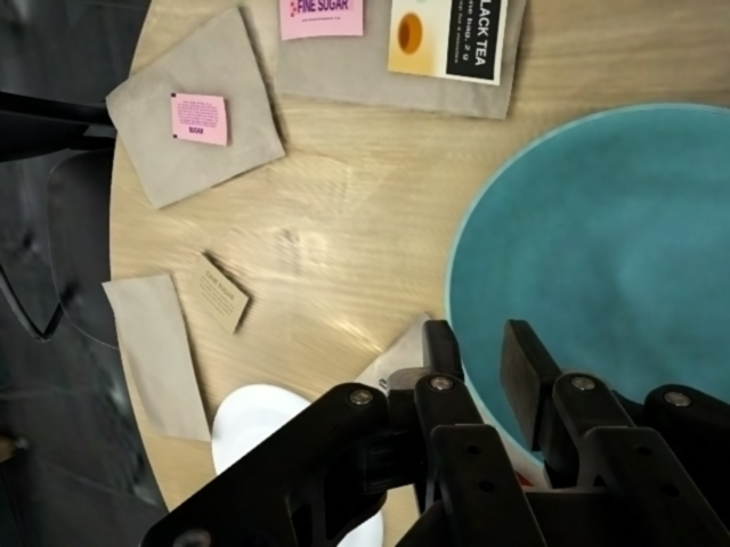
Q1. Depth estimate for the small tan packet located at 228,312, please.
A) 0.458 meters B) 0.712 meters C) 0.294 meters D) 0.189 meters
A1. A) 0.458 meters

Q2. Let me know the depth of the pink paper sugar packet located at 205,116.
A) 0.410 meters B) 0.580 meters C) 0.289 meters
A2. A) 0.410 meters

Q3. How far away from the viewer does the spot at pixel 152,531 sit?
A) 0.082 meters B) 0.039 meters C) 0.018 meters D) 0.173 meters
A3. A) 0.082 meters

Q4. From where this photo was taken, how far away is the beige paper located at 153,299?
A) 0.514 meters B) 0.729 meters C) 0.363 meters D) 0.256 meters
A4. A) 0.514 meters

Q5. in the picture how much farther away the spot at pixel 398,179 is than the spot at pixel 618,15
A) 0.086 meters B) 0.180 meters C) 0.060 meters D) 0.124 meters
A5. A) 0.086 meters

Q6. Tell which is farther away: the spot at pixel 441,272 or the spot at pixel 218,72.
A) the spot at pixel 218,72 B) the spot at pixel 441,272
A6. A) the spot at pixel 218,72

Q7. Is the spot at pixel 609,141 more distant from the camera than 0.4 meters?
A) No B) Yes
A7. A) No

